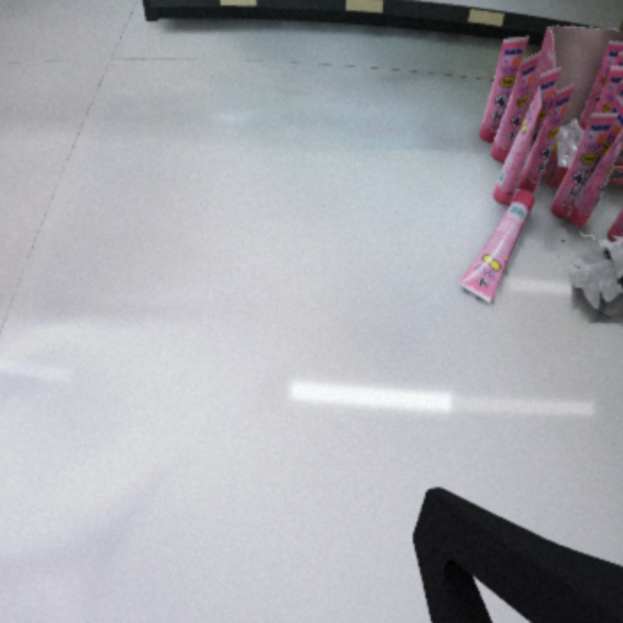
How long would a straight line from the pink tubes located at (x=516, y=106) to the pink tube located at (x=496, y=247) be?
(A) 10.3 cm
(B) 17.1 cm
(B)
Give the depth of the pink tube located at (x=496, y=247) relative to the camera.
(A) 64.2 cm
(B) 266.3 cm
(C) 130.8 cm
(A)
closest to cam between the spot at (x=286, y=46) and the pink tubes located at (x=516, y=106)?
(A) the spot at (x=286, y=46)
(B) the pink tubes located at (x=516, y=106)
(B)
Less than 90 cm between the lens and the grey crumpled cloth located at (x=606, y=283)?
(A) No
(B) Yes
(B)
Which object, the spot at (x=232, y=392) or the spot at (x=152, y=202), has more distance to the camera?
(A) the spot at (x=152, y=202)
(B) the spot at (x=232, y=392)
(A)
